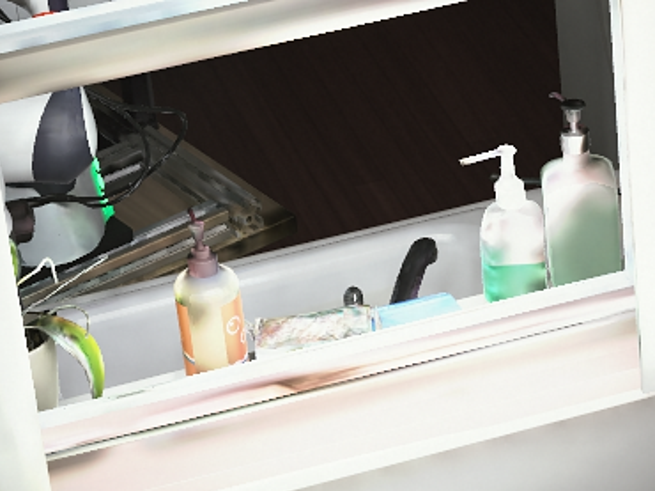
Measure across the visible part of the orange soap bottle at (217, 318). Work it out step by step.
Actual size ≈ 6.1 cm
Endpoints: (179, 323), (242, 315)
Size in the image = √((242 - 179)² + (323 - 315)²) = 64 px
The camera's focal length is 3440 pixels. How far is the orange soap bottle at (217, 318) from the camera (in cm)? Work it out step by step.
Distance from the camera = focal length · actual size / size in the image = 3440 · 6.1 / 64 = 327.9 cm
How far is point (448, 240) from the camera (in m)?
4.047
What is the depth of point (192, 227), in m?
3.259
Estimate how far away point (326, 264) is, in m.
4.019
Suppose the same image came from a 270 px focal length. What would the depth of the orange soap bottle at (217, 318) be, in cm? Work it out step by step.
Distance from the camera = focal length · actual size / size in the image = 270 · 6.1 / 64 = 25.7 cm
